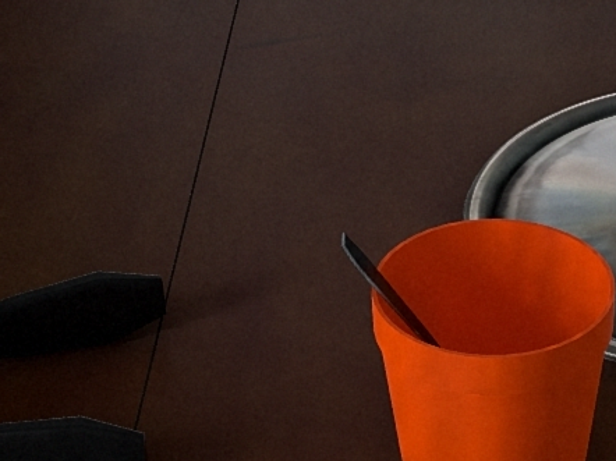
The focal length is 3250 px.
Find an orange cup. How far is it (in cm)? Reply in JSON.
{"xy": [514, 337], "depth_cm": 110.2}
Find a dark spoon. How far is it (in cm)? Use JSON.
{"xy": [386, 293], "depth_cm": 104.6}
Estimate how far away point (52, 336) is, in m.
1.164
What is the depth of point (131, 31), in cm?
135.5
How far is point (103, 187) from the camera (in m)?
1.260
